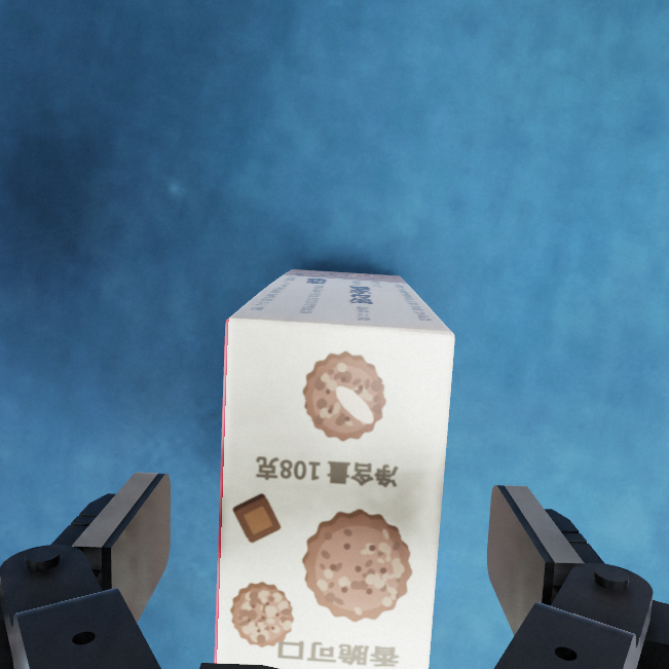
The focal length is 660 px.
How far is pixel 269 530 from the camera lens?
14.1 centimetres

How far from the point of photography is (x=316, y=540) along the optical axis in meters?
0.141

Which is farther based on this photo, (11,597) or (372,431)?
(372,431)

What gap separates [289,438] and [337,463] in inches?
0.45

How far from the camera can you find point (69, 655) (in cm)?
7.3

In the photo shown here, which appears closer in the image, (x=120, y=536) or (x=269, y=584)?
(x=120, y=536)

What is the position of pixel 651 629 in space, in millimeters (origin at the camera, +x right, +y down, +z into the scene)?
(47, 44, 98)

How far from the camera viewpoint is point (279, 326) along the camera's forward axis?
0.134m

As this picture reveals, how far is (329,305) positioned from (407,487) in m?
0.049

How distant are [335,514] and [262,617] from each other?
0.029m

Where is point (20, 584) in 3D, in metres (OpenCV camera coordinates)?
(-0.045, 0.036, 0.096)

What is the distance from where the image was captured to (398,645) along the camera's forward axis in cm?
14.5

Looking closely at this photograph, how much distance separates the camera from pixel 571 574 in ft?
0.340

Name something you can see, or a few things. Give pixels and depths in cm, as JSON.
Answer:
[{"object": "small food box", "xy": [373, 451], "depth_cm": 13.8}]

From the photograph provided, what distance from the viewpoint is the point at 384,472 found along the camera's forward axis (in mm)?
138

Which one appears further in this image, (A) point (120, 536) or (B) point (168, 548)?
(B) point (168, 548)

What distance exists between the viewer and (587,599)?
97 millimetres
